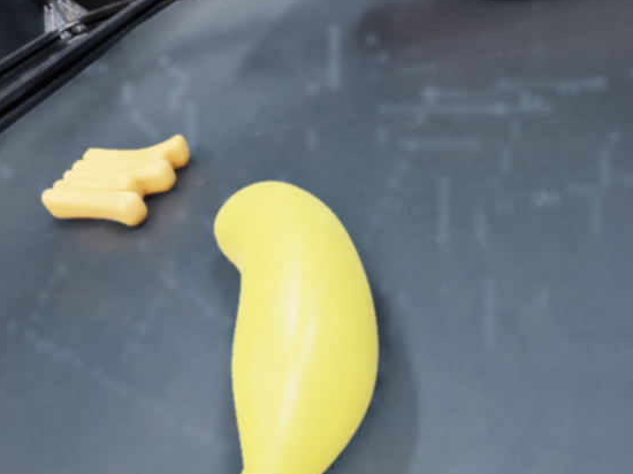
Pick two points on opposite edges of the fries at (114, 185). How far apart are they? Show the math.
Physical size: about 6.3 cm
Edges: (41, 198), (175, 176)
Size in pixels = sqrt((175 - 41)^2 + (198 - 176)^2) = 136 px
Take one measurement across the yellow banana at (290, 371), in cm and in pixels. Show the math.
Physical size: about 2.7 cm
Edges: (232, 370), (376, 373)
Size in pixels = sqrt((376 - 232)^2 + (373 - 370)^2) = 144 px
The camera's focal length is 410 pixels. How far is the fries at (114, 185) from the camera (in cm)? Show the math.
Distance from the camera = focal length * physical size / size in pixels = 410 * 6.3 / 136 = 19.0 cm
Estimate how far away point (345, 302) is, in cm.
7.7
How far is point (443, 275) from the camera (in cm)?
10.8
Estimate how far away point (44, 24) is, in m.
0.588
